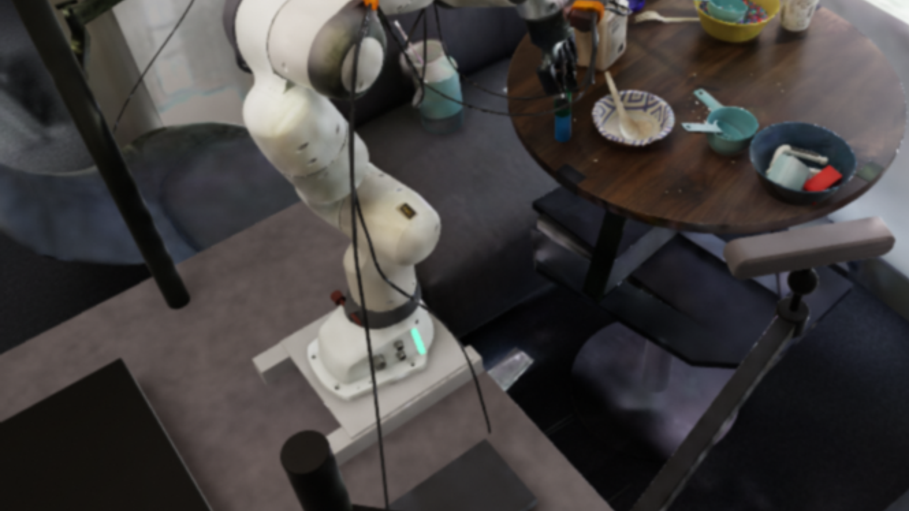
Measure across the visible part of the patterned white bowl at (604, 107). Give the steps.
Real size ≈ 14.6 cm
Opposite edges: (593, 118), (673, 118)
Apparent size = 673 − 593 = 80 px
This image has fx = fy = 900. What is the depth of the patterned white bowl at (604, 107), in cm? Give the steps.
Distance from the camera = focal length × real size / apparent size = 900 × 14.6 / 80 = 164.2 cm
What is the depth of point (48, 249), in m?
2.216
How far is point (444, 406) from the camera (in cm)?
156.5
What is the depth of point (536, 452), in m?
1.501
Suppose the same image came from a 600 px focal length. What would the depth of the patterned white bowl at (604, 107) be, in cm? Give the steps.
Distance from the camera = focal length × real size / apparent size = 600 × 14.6 / 80 = 109.5 cm
